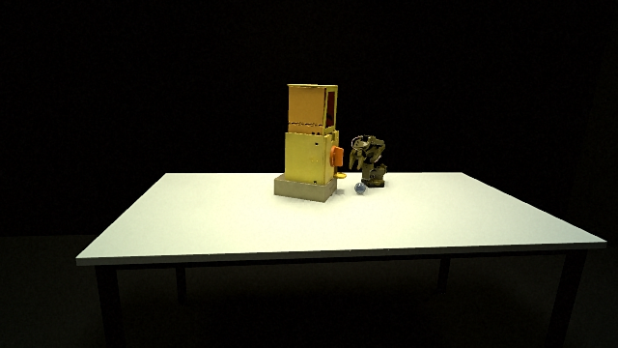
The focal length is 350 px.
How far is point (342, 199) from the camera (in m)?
1.475
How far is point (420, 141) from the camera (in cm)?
289.2
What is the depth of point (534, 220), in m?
1.304
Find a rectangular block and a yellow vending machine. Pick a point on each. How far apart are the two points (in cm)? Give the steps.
Rectangular block: at (289, 187), depth ≈ 146.8 cm
Yellow vending machine: at (311, 151), depth ≈ 140.7 cm
Difference across the image ≈ 17.5 cm
Depth difference = 146.8 − 140.7 = 6.1 cm
Distance = √(difference across the image² + depth difference²) = √(17.5² + 6.1²) = 18.5 cm
